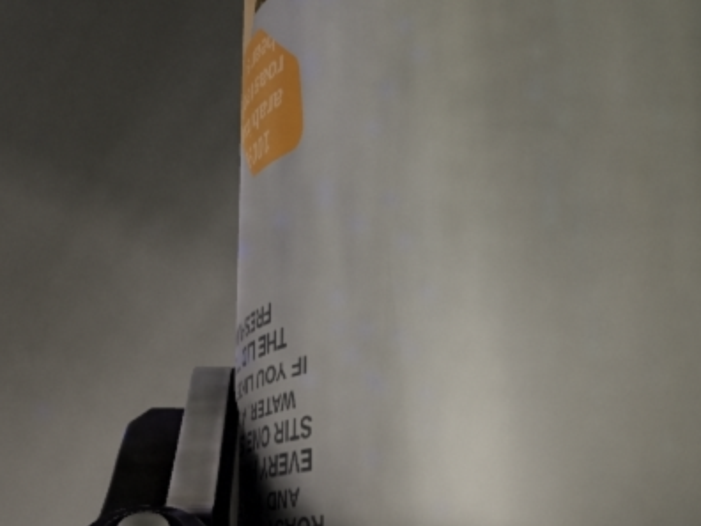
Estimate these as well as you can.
pixel (x=121, y=392) behind pixel (x=284, y=4) (depth): 30 cm
camera-nearest of pixel (x=540, y=519) and pixel (x=250, y=434): Pixel (x=540, y=519)
depth to pixel (x=250, y=452): 14 cm
